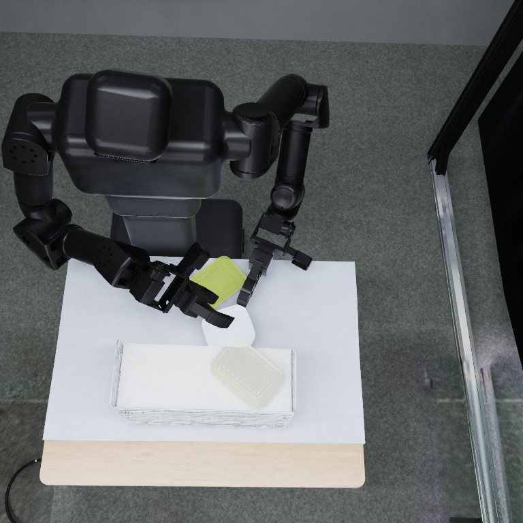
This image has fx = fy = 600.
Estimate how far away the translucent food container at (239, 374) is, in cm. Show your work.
Actual span ≈ 16.2 cm
Edge pixels: (219, 350), (274, 396)
Span in pixels = √((274 − 219)² + (396 − 350)²) = 72 px
Depth = focal length × actual span ÷ span in pixels = 600 × 16.2 ÷ 72 = 135.0 cm
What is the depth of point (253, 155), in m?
1.255
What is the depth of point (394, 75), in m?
2.820
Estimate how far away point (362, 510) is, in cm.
204.9
